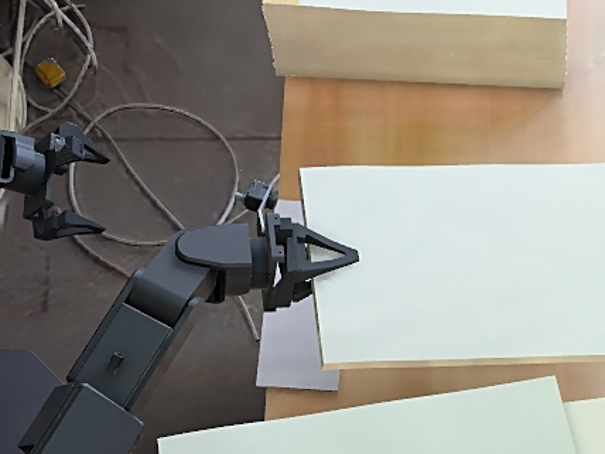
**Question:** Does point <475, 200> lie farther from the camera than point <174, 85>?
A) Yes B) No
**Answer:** B

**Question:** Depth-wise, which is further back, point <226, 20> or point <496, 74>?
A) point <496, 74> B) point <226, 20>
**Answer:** B

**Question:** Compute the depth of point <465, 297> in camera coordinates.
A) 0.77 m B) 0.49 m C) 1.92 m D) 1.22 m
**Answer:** C

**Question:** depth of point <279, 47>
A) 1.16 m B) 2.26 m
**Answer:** B

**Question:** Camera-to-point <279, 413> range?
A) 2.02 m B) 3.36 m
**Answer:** A

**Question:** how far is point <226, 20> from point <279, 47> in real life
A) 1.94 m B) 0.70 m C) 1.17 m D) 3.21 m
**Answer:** C

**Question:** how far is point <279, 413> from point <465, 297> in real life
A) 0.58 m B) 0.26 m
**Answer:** B

